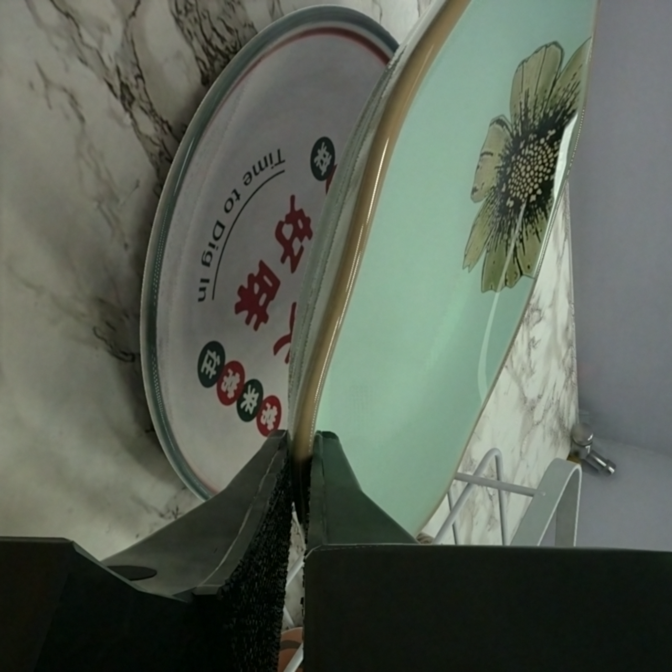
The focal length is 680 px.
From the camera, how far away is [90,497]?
0.23 metres

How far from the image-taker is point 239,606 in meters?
0.08

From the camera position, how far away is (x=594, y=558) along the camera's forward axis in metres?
0.04

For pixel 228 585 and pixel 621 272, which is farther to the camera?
pixel 621 272

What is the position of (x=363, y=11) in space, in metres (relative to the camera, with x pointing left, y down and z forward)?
(-0.012, -0.139, 0.290)

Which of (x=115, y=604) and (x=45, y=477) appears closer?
(x=115, y=604)

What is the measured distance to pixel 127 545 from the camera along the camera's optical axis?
24.7 centimetres

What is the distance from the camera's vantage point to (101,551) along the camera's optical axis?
0.24m

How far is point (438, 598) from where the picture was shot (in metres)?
0.04

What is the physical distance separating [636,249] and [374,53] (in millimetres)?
460

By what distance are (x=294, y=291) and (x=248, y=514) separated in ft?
0.64

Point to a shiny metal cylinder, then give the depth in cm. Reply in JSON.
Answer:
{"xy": [583, 452], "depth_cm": 85.9}

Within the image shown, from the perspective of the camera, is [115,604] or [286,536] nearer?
[115,604]

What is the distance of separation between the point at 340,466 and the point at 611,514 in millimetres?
826

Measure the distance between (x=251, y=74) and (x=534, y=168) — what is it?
116 millimetres

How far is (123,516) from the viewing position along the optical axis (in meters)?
0.24

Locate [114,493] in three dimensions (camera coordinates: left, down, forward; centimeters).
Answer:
(7.7, 5.5, 23.5)

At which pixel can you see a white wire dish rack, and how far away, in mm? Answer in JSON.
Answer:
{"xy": [544, 500], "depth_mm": 285}

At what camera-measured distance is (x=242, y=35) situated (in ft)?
0.77
